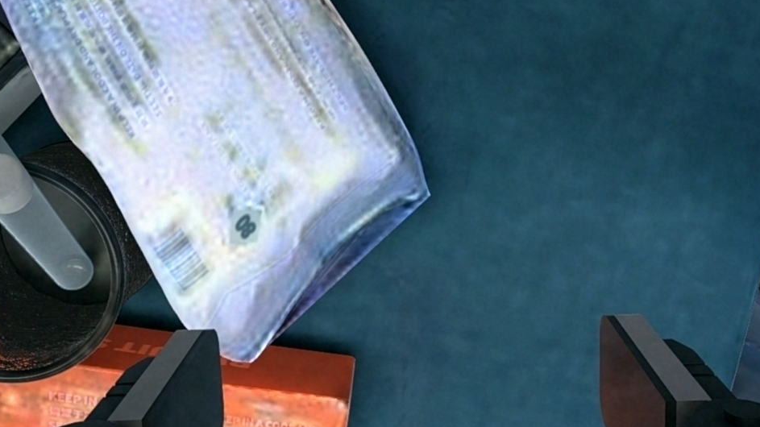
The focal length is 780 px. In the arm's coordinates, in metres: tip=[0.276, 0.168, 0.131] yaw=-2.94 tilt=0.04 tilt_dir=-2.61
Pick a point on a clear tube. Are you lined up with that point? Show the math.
Clear tube: at (11, 210)
Where the gripper would land: (390, 177)
Error right in the image ≈ -0.138 m
Error up in the image ≈ 0.007 m, ignoring height (the point only appears below the landing spot because of the viewpoint)
Image right, in the arm's axes = (cos(yaw), sin(yaw)) = (cos(-2.94), sin(-2.94)) = (-0.980, -0.200)
Image up, in the arm's axes = (-sin(yaw), cos(yaw)) = (0.200, -0.980)
Move = error right × image right + error up × image up = -0.138 × (-0.980, -0.200) + 0.007 × (0.200, -0.980) = (0.137, 0.021) m
Goal = tip + move = (0.276, 0.168) + (0.137, 0.021) = (0.413, 0.189) m
Length of the move = √(0.137² + 0.021²) = 0.139 m
Lined up (within 0.02 m)? 0.139 ≥ 0.02, so no
